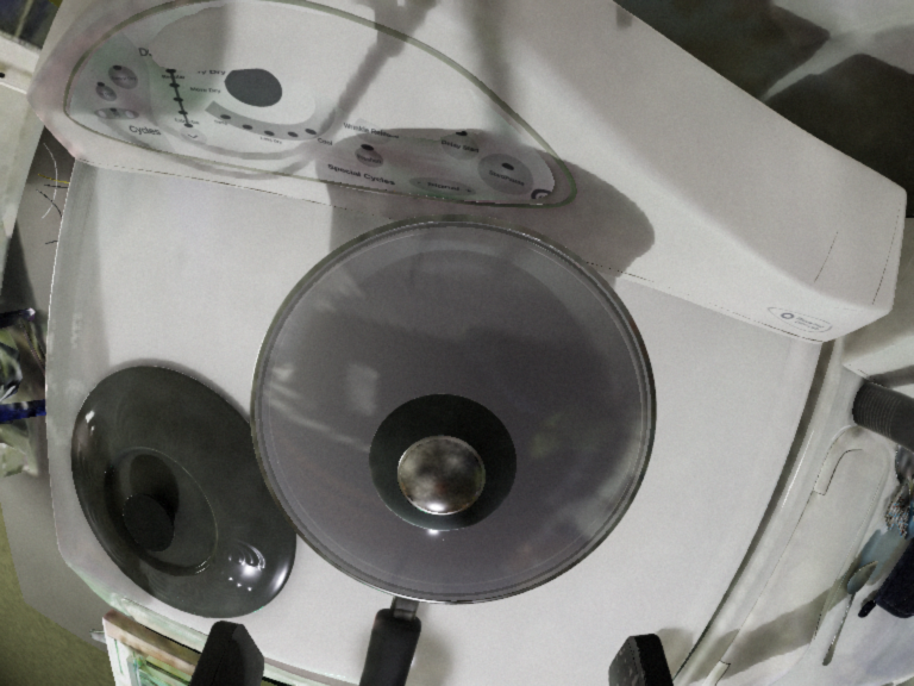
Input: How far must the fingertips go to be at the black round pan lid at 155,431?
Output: 311 millimetres.
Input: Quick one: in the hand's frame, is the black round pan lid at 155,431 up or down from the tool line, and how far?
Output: Down: 88 millimetres.
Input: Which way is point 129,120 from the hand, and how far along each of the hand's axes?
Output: Left: 215 millimetres, up: 141 millimetres, forward: 215 millimetres.
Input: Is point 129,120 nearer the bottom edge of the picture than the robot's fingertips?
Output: No.
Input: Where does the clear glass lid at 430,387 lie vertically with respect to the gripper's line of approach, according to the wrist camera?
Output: Up: 13 millimetres.
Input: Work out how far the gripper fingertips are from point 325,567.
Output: 291 millimetres.
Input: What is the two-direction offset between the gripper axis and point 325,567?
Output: Left: 102 millimetres, down: 208 millimetres.
